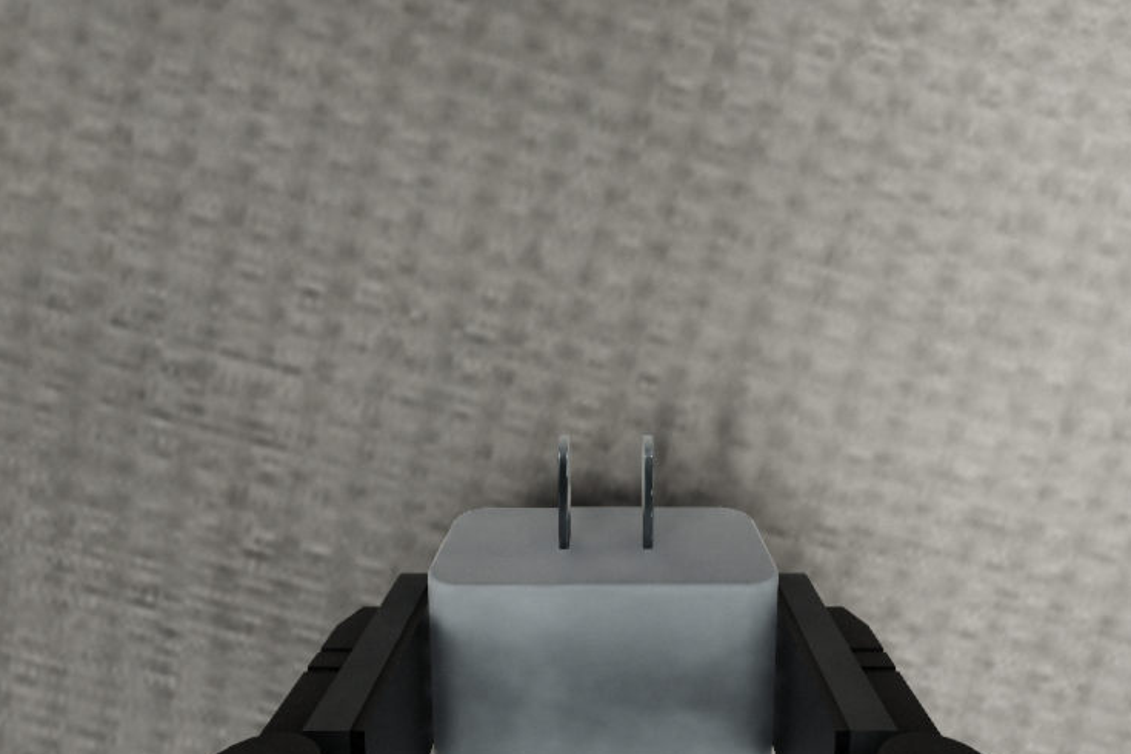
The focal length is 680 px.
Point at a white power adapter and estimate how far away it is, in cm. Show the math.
Location: (591, 683)
Endpoints: (431, 668), (775, 668)
Apparent span = 775 - 431 = 344 px
True span ~ 4.7 cm
Distance = focal length * true span / apparent span = 680 * 4.7 / 344 = 9.3 cm
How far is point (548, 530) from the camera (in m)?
0.11
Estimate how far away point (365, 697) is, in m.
0.08
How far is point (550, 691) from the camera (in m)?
0.09
